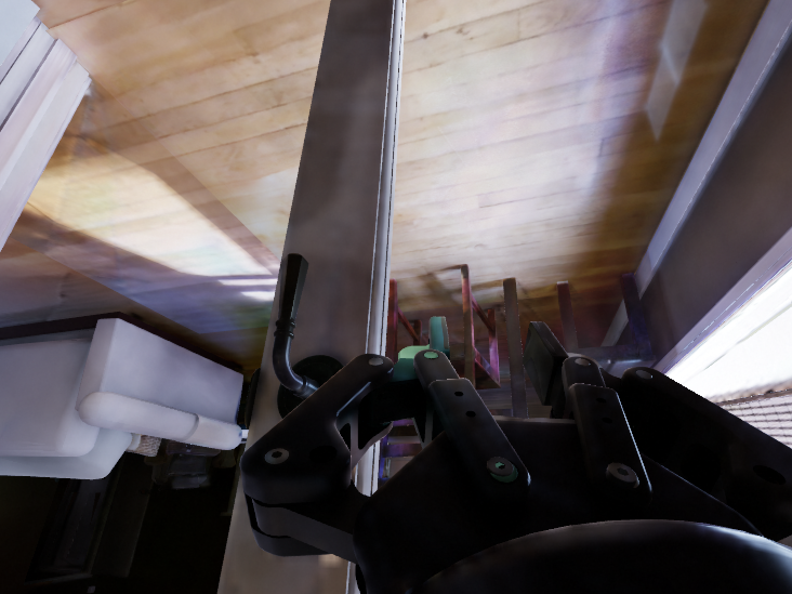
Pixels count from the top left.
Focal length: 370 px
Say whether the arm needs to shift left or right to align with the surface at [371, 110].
Left, I think.

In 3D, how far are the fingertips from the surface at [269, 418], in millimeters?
Around 232 mm, I'd say.

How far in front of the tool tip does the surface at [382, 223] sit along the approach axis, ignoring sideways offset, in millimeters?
The surface at [382, 223]: 242 mm.

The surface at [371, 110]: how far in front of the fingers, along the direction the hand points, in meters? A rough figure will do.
0.37 m along the approach axis.

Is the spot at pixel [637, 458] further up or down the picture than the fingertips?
The spot at pixel [637, 458] is further down in the picture.

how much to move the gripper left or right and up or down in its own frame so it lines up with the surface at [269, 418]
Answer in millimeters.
Move the gripper 164 mm left and 127 mm down.

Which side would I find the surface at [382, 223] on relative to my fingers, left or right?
Pretty sure it's left.

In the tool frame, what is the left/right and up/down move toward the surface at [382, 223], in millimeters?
Aligning the claw with the surface at [382, 223] in gripper coordinates takes 72 mm left and 16 mm up.

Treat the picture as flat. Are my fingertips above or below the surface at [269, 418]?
In the picture, the fingertips are above the surface at [269, 418].

